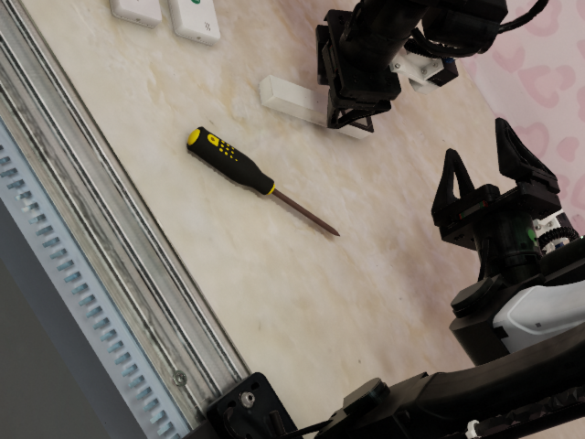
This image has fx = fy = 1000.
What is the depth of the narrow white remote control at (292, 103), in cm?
113.3
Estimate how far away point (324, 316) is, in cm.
100.1
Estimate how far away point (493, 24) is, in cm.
97.4
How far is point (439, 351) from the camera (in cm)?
110.8
